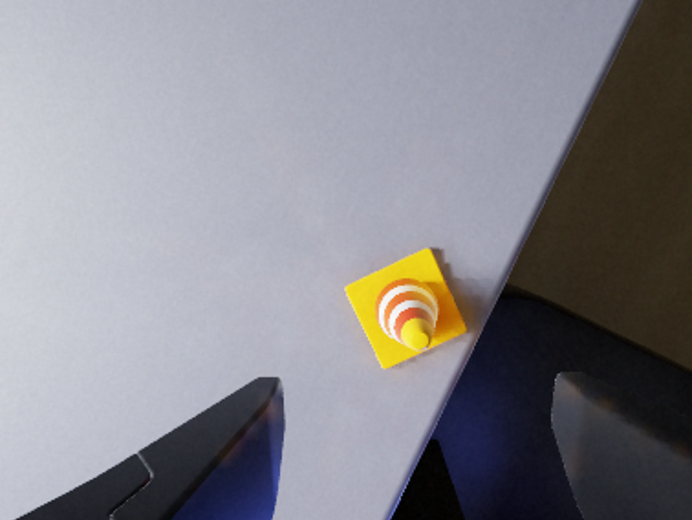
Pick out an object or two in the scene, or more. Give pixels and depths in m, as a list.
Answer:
- toy traffic cone (427, 314): 0.150 m

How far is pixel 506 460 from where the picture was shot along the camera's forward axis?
716 millimetres

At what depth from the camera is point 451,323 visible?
0.583ft

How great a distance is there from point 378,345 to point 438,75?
0.079 meters

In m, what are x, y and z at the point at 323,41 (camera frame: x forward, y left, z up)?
(0.175, 0.006, 0.059)

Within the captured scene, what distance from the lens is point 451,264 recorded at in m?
0.179

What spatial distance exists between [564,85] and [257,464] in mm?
141

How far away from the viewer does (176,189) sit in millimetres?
179

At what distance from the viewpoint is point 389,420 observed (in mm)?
183

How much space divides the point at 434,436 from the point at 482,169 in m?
0.598

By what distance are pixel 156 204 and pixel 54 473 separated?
3.61 inches

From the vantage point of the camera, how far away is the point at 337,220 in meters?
0.179

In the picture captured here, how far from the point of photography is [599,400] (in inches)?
3.34

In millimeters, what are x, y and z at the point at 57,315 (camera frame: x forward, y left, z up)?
(183, 86, -18)

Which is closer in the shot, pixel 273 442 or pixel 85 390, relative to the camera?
pixel 273 442

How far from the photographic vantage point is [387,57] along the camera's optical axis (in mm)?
175
